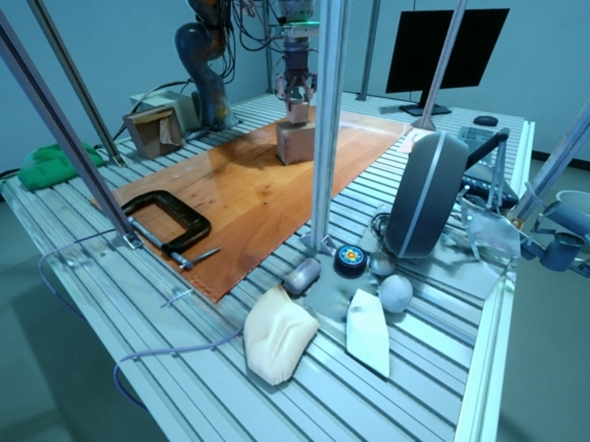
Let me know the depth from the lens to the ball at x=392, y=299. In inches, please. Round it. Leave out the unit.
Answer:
17
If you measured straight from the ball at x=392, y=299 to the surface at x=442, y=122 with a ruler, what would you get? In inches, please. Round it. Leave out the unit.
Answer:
46
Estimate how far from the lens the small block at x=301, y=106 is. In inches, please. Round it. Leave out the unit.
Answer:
32
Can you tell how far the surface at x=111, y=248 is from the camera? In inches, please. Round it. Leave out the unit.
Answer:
25
